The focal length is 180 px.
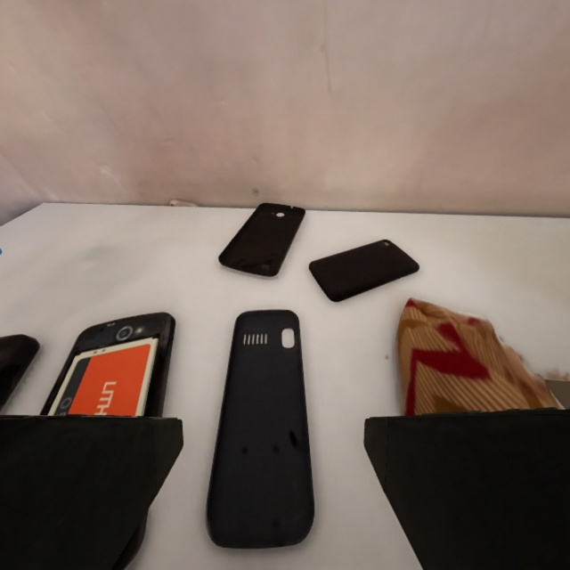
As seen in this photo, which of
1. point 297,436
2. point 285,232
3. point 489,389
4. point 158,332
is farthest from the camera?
point 285,232

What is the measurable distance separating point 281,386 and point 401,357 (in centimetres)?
8.5

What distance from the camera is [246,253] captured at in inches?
7.94

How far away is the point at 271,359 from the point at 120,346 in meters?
0.111

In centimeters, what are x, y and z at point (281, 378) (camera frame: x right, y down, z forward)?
(-0.2, 6.5, 12.2)

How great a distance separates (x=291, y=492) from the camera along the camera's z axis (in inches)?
3.55

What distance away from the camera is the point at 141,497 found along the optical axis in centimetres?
4.8

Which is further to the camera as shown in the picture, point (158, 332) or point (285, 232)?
point (285, 232)

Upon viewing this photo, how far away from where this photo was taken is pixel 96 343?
0.426 feet

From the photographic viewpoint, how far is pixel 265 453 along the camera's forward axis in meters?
0.099

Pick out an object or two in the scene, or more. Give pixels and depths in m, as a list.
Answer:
- black back cover [270, 425]: 0.107 m
- black open back phone [112, 337]: 0.133 m

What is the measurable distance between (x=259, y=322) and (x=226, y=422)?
2.67 inches

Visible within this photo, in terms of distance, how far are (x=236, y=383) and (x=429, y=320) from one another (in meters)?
0.144

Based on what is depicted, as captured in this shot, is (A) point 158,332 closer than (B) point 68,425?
No

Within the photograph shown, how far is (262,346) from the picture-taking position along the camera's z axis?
136 millimetres

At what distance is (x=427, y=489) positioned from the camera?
0.129 ft

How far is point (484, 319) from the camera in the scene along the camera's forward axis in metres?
0.135

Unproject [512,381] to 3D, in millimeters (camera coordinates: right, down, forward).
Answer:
(114, 48, 88)
